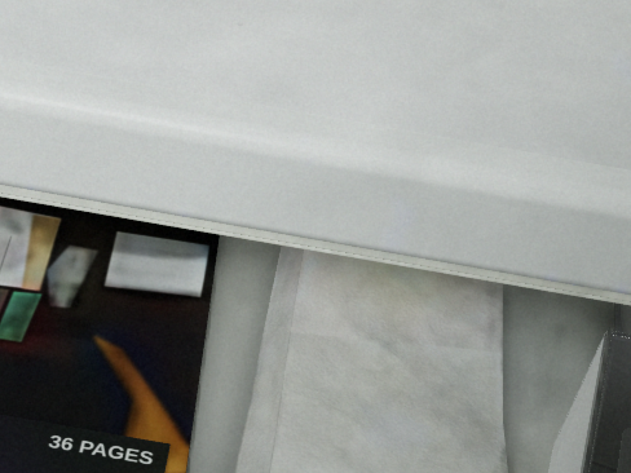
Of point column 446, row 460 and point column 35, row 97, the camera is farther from point column 446, row 460.
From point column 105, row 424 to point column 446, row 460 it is 127 mm.
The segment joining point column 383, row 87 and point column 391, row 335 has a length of 202 mm.
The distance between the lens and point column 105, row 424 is 423 mm.
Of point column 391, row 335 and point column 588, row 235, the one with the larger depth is point column 391, row 335.
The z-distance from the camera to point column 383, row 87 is 274 mm.
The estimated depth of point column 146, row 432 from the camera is 423 mm.
